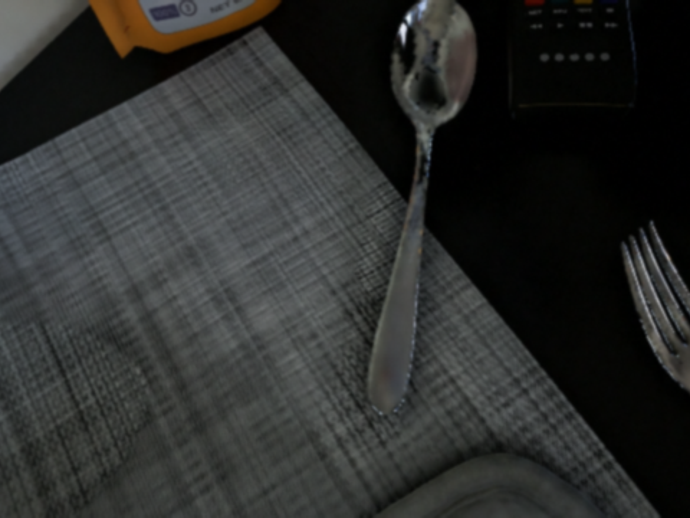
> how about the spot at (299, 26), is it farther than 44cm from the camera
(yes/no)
No
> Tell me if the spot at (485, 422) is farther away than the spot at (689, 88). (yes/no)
No
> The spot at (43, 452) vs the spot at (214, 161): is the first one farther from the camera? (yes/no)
No
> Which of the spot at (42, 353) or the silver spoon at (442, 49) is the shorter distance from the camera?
The spot at (42, 353)
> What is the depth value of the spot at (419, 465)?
About 18.2cm
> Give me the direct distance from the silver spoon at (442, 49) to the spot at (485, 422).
About 15.0cm
